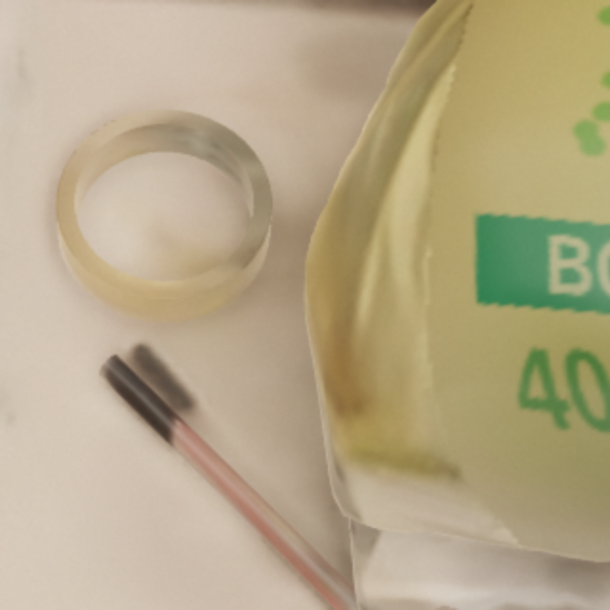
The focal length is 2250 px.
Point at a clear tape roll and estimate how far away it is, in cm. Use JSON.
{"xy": [94, 151], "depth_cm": 96.6}
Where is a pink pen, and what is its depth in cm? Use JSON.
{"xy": [166, 424], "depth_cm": 92.4}
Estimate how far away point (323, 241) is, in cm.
84.5
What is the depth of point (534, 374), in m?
0.786
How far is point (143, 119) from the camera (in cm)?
97.3
